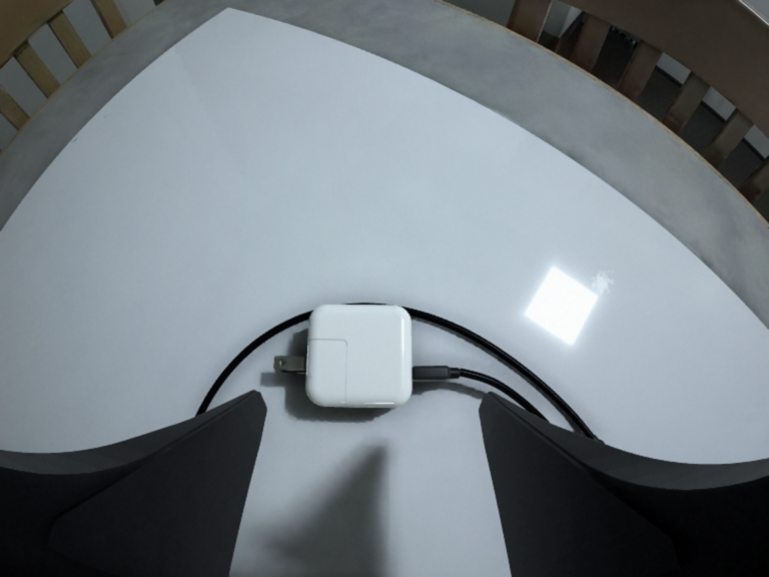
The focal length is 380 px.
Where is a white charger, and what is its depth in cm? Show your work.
Position in the image: (378, 353)
Edge pixels: (274, 356), (411, 356)
Size in the image = 411 − 274 = 137 px
Actual size ≈ 6.1 cm
Distance from the camera = focal length × actual size ÷ size in the image = 380 × 6.1 ÷ 137 = 16.9 cm
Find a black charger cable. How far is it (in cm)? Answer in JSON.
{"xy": [488, 346], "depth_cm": 18.4}
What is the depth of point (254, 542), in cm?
15.4
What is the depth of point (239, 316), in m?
0.192
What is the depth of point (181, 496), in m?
0.065
